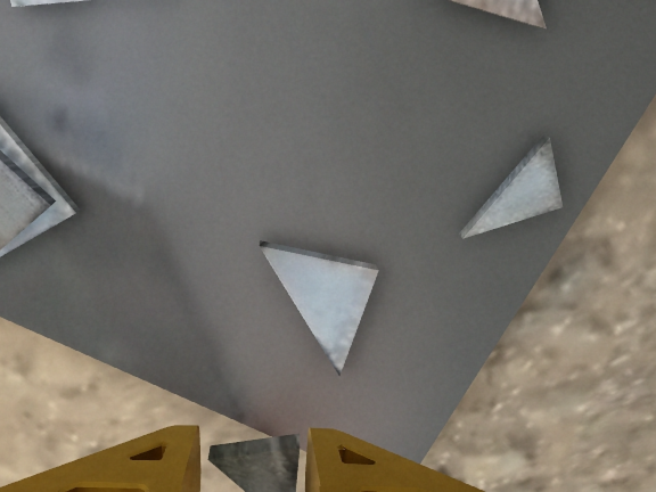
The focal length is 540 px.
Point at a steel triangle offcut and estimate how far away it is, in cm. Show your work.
Location: (262, 469)
Endpoints: (211, 462), (298, 462)
Size in pixels = 298 - 211 = 87 px
True size ≈ 1.4 cm
Depth = focal length * true size / size in pixels = 540 * 1.4 / 87 = 8.7 cm
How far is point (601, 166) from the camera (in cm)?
11.6
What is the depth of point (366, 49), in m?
0.108
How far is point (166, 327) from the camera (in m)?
0.139
